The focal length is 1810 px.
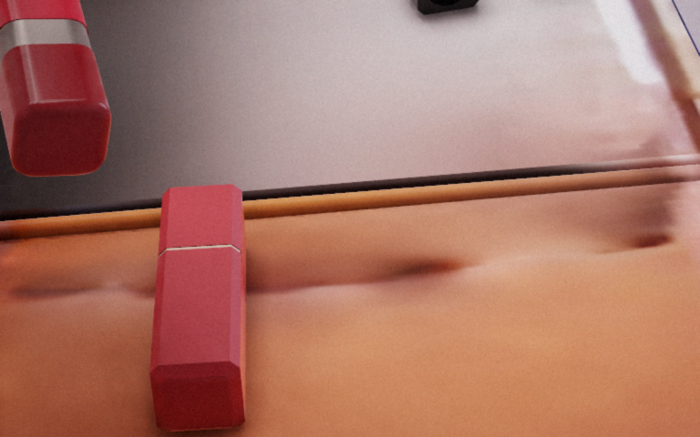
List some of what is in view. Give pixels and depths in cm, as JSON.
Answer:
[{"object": "lipstick", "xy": [44, 73], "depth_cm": 38.3}]

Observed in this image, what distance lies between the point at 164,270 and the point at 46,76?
7.3 cm

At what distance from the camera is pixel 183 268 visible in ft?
1.442

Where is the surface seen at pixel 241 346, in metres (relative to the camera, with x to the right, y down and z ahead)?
(-0.025, 0.030, 0.426)

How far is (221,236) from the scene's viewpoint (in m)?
0.450

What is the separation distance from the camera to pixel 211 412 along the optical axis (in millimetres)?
416

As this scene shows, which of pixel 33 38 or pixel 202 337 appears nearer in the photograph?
pixel 33 38

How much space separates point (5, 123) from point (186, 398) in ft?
0.248

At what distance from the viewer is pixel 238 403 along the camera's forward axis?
41.6cm

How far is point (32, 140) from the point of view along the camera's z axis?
38.1cm

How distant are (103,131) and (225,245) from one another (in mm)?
71

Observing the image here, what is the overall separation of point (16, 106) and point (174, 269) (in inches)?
3.00

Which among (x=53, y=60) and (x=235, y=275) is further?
(x=235, y=275)

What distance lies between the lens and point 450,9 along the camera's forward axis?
1.914 feet

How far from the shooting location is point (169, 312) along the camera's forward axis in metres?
0.425

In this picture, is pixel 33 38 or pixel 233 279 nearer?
pixel 33 38

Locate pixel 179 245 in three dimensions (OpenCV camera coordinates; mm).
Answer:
(-42, 7, 448)

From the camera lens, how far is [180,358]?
411 mm
